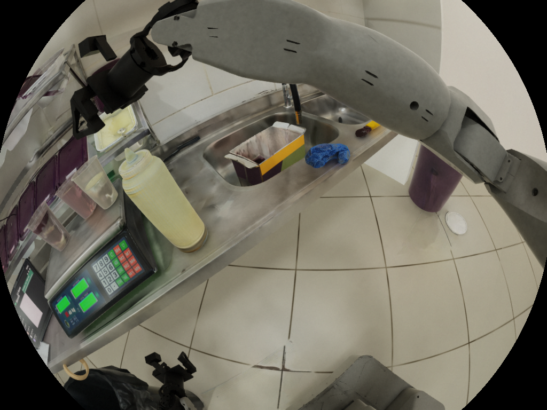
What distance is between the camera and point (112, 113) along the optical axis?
0.392 metres

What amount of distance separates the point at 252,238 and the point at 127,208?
0.298 meters

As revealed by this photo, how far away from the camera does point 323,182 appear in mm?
407

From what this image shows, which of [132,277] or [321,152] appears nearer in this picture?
[132,277]

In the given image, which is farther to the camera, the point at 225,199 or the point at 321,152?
the point at 321,152

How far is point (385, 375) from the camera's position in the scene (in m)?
0.453

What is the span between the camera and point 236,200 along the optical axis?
0.422 meters

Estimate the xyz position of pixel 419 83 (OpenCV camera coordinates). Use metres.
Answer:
(0.138, -0.116, 0.118)

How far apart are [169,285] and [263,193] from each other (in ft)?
0.896

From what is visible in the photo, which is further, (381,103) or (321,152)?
(321,152)

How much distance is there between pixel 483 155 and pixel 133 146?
29.08 inches

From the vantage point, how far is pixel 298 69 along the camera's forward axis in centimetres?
14.7

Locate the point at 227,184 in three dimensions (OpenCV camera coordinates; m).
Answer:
(-0.114, -0.051, 0.468)

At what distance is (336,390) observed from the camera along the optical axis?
46.4 centimetres

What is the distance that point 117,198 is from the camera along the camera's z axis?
1.072 ft

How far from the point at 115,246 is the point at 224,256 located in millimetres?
218

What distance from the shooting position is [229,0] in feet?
0.306
